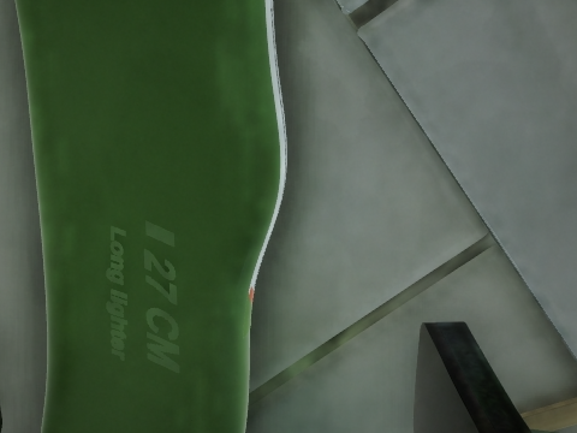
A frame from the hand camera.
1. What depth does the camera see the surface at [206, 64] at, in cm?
The depth of the surface at [206, 64] is 10.7cm.
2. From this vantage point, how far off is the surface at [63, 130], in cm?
Seen from the camera, the surface at [63, 130] lies at a depth of 10.9cm.
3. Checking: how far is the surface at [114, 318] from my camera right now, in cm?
Seen from the camera, the surface at [114, 318] lies at a depth of 11.9cm.
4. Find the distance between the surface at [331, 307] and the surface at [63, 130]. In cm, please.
The distance of the surface at [331, 307] from the surface at [63, 130] is about 6.3cm.
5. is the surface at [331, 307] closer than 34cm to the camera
yes
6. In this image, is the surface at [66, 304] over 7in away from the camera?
no
